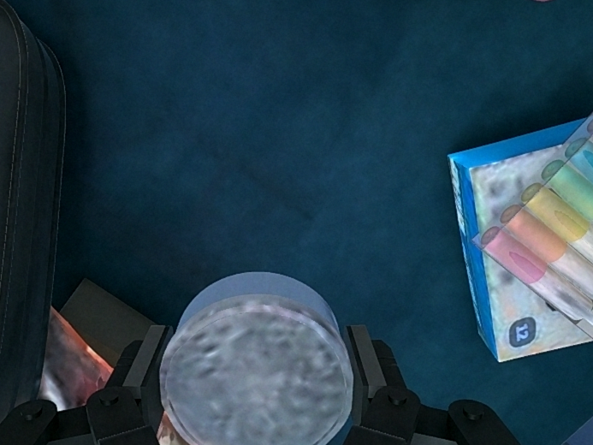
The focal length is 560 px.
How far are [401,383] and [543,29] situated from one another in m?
0.229

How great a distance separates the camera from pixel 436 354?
1.209 feet

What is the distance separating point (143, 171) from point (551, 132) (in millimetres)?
228

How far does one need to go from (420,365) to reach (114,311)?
7.79 inches

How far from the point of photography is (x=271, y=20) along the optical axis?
0.297 meters

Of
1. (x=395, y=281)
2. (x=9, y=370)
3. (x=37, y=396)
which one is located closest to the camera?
(x=9, y=370)

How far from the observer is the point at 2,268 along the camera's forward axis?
0.229 meters

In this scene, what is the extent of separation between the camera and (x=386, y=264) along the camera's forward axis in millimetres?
346

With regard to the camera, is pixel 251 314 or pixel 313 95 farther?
pixel 313 95

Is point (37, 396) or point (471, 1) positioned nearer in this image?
point (37, 396)

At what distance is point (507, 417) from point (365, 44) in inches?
10.38

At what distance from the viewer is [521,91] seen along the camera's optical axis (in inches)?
12.45

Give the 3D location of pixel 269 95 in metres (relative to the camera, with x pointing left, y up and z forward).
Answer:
(0.015, 0.070, 0.310)

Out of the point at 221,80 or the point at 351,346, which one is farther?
the point at 221,80

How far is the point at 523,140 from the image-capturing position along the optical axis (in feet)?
1.027

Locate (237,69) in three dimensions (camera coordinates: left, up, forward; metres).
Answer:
(0.032, 0.083, 0.304)

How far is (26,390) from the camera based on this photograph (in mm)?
247

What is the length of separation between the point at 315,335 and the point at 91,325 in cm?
18.2

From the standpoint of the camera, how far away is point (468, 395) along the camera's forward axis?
1.246 ft

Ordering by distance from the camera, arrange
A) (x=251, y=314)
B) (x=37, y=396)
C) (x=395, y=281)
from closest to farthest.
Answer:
(x=251, y=314), (x=37, y=396), (x=395, y=281)

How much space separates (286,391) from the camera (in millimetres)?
175

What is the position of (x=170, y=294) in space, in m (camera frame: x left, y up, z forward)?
(0.078, -0.045, 0.345)
